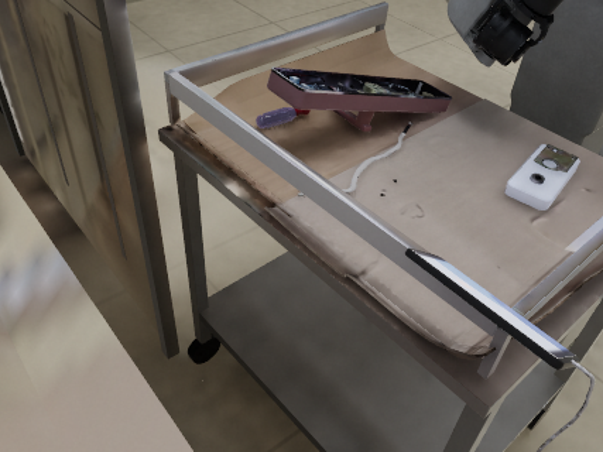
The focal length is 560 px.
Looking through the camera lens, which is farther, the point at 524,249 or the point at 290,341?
the point at 290,341

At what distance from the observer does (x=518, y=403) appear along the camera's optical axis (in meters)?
1.12

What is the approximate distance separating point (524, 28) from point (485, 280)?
0.38 m

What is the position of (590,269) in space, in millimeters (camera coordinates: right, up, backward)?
(350, -52, -683)

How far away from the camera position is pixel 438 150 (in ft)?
2.98

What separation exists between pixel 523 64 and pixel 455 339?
0.72 metres

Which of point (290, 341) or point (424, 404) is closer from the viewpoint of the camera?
point (424, 404)

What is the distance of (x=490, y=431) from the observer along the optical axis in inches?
42.03

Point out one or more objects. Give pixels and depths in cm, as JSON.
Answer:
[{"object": "white rectangular box", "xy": [523, 189], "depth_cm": 80.6}, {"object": "thin black screen", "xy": [514, 326], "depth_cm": 46.4}, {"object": "metal plate", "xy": [562, 165], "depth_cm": 84.4}, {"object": "long reddish-pink housing", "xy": [380, 88], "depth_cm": 91.4}]

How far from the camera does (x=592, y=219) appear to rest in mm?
801

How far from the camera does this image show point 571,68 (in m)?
1.06

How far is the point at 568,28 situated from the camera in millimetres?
1030

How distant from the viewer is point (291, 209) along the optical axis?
0.78 meters

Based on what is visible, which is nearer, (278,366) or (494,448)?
(494,448)

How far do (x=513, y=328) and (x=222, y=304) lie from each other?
87.3cm

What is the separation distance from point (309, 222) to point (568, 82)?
0.64m

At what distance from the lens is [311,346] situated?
1.19m

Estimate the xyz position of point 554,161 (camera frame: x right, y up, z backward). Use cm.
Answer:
(38.1, 9.7, -85.2)
